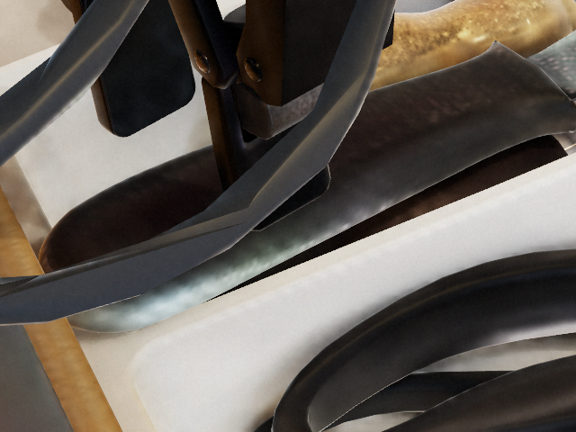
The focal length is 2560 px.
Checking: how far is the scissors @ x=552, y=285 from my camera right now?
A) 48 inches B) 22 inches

B

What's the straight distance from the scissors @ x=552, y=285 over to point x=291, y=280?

2 inches

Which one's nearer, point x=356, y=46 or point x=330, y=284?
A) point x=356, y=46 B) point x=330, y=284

A

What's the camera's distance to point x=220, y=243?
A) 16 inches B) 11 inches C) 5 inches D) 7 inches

B

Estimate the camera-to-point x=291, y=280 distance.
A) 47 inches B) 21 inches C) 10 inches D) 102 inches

B

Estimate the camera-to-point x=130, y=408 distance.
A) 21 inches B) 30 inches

A

